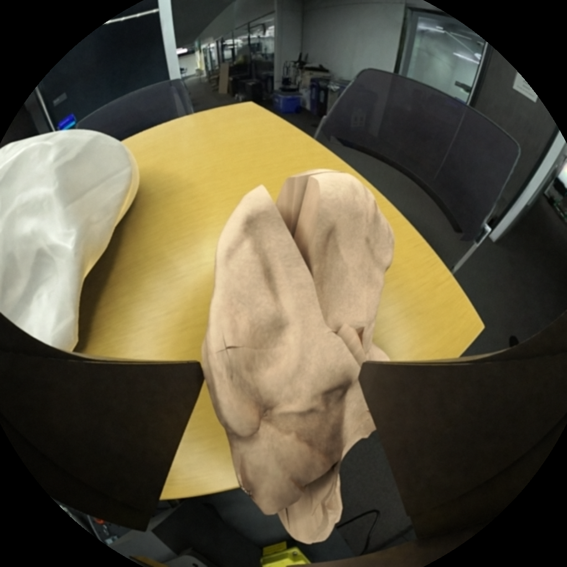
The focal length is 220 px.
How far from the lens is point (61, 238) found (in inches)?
4.34

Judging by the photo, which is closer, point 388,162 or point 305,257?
point 305,257

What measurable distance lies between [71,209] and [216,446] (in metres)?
0.24

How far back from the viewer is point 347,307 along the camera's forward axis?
12.7 cm

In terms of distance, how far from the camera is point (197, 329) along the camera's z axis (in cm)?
19.1

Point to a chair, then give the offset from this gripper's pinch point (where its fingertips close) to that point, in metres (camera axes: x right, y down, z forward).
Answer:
(458, 158), offset (0.403, -0.328, 0.232)

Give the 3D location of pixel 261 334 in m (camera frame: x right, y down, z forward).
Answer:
(-0.010, 0.022, 0.093)

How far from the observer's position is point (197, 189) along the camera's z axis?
0.983 feet

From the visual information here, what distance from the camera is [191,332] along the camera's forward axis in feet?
0.62

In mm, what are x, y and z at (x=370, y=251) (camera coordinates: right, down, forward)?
(52, -19, 122)

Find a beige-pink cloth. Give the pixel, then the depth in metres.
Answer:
[259, 341], 0.092 metres

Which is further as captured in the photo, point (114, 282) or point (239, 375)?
point (114, 282)

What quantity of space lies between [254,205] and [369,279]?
3.20 inches

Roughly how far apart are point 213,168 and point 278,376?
0.36 metres

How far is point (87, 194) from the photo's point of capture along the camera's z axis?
0.14 meters

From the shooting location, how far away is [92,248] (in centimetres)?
14.6

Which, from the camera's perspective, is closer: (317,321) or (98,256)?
(317,321)

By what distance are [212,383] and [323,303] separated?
0.231 feet

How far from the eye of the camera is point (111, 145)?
15.4 centimetres
